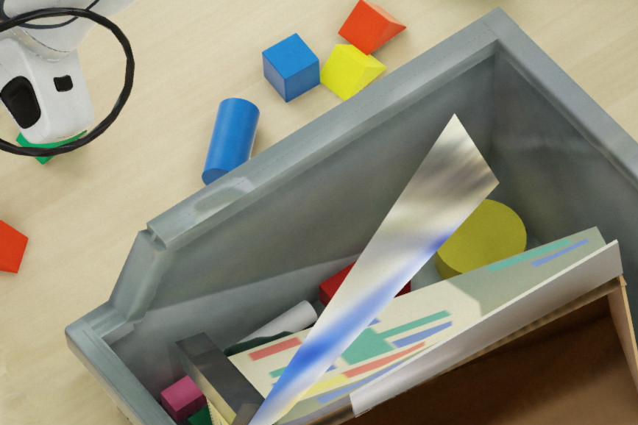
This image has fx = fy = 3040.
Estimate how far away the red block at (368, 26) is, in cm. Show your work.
Physical span ~ 3.3 cm
Edges: (350, 13), (387, 41)
Span in the image = sqrt((387 - 350)**2 + (41 - 13)**2) = 46 px
Distance = focal length * physical span / span in the image = 3040 * 3.3 / 46 = 218.1 cm
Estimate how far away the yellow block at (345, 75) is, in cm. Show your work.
Physical span ~ 3.6 cm
Edges: (333, 92), (363, 53)
Span in the image = sqrt((363 - 333)**2 + (92 - 53)**2) = 49 px
Distance = focal length * physical span / span in the image = 3040 * 3.6 / 49 = 223.3 cm
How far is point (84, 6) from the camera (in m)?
1.88
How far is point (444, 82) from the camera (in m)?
1.94
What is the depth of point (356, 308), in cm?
164.2
